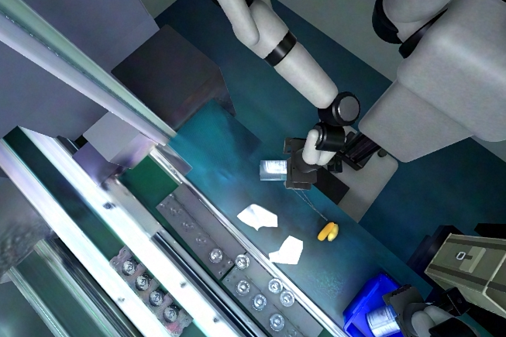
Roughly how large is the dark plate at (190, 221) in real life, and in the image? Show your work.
Physical size ≈ 26.6 cm
Edge pixels: (169, 194), (232, 265)
Apparent size = sqrt((232 - 169)^2 + (265 - 194)^2) = 95 px
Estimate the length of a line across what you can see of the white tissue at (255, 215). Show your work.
Physical size ≈ 9.7 cm
Edge pixels: (244, 209), (274, 226)
Apparent size = sqrt((274 - 244)^2 + (226 - 209)^2) = 34 px
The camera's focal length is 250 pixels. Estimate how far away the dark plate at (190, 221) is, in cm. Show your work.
Distance = focal length * physical size / apparent size = 250 * 26.6 / 95 = 70.0 cm
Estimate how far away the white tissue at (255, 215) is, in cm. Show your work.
Distance = focal length * physical size / apparent size = 250 * 9.7 / 34 = 71.3 cm
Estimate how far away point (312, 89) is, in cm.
44.2
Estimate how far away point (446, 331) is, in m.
0.396
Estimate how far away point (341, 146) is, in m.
0.501
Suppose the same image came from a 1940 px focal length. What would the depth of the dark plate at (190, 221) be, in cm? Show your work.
Distance = focal length * physical size / apparent size = 1940 * 26.6 / 95 = 543.2 cm
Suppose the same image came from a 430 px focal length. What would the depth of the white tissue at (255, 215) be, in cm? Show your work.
Distance = focal length * physical size / apparent size = 430 * 9.7 / 34 = 122.7 cm
